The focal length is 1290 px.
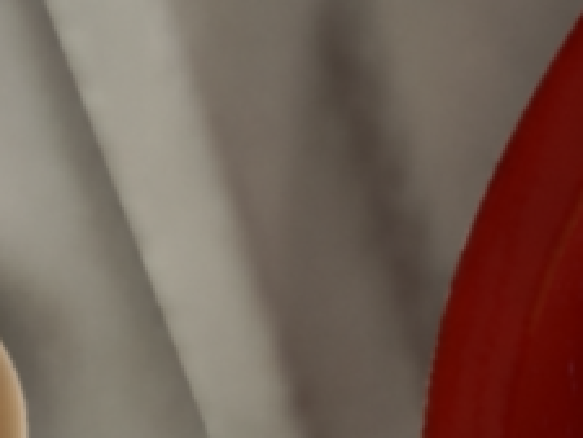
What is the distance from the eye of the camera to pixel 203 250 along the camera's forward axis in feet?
0.45

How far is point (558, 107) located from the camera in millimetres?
93

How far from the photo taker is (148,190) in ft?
0.44

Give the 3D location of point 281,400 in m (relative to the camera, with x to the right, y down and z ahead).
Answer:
(-0.001, 0.020, 0.144)

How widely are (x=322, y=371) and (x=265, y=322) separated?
1.2 cm

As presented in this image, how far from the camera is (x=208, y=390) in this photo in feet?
0.47

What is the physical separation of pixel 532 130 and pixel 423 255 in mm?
69

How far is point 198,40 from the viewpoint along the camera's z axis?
0.13 m

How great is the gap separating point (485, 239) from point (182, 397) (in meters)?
0.09

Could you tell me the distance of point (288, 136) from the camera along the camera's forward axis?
144 mm

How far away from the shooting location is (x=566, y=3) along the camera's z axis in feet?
0.48

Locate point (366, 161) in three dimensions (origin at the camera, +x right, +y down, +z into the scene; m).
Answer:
(0.009, -0.007, 0.157)

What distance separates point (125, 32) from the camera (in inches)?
5.03

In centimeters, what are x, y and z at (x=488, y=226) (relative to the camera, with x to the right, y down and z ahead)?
(1.5, 0.1, 9.7)

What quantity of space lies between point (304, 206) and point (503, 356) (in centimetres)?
4.8

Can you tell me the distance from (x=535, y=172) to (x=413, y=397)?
0.08 m

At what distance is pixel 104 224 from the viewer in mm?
173
